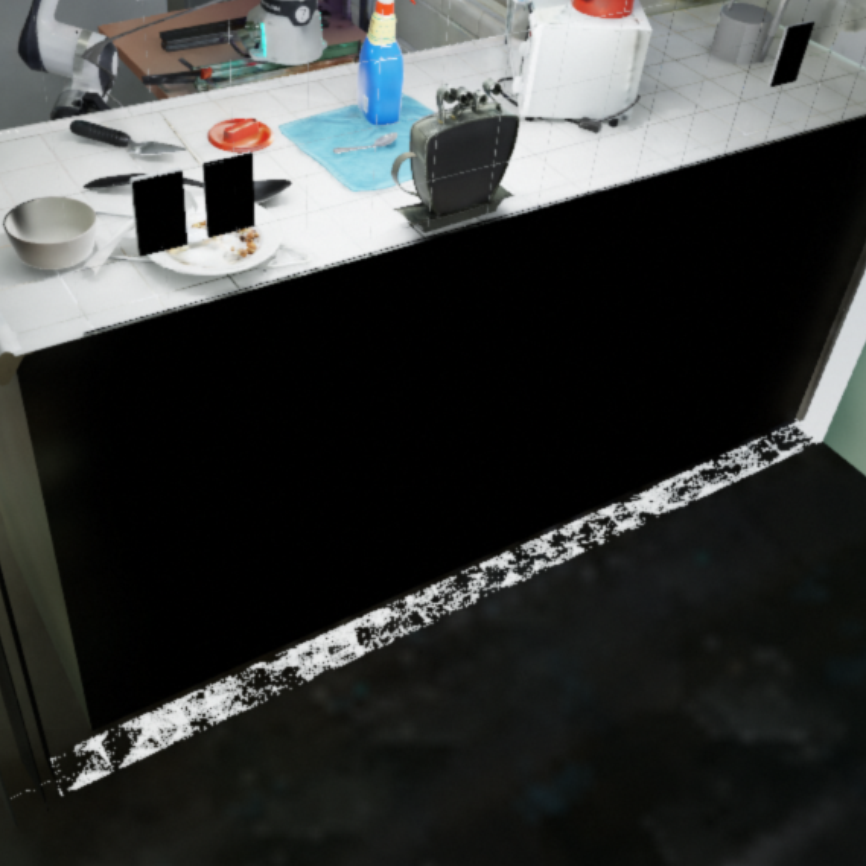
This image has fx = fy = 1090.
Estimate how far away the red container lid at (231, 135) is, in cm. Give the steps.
True size ≈ 11.9 cm
Edges: (207, 135), (273, 135)
Size in the image = 273 − 207 = 66 px
Depth = focal length × true size ÷ size in the image = 1090 × 11.9 ÷ 66 = 196.5 cm
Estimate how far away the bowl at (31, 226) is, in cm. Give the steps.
True size ≈ 13.6 cm
Edges: (6, 232), (95, 232)
Size in the image = 95 − 6 = 89 px
Depth = focal length × true size ÷ size in the image = 1090 × 13.6 ÷ 89 = 166.6 cm
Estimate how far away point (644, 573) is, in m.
2.485
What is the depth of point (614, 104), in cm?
209.5
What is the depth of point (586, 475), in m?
2.521
